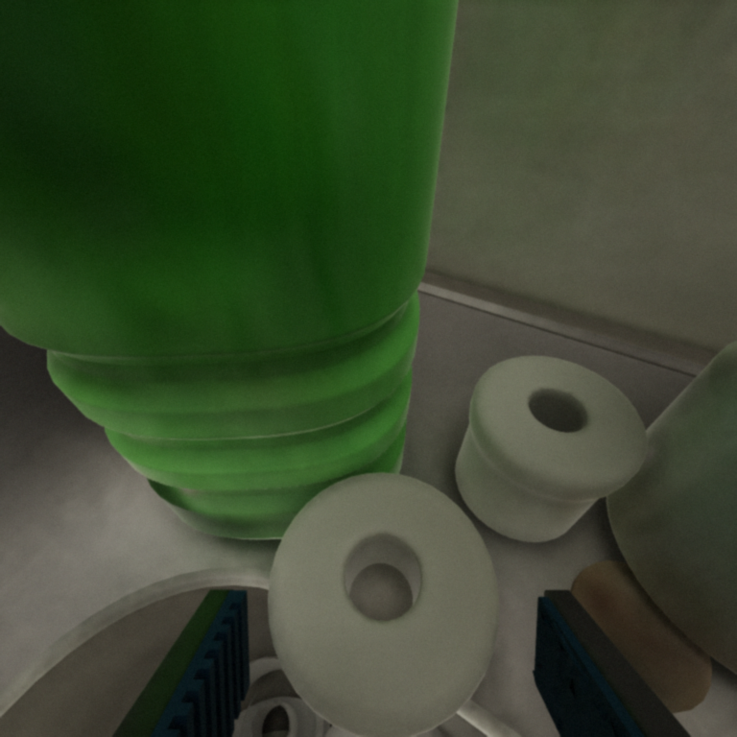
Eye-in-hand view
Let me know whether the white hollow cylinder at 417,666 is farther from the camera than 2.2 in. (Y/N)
Y.
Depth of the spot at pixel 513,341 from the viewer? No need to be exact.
About 9 in.
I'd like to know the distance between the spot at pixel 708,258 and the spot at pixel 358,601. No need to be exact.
About 10 in.
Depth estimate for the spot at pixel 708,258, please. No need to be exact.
About 8 in.
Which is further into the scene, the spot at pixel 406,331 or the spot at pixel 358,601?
The spot at pixel 358,601.
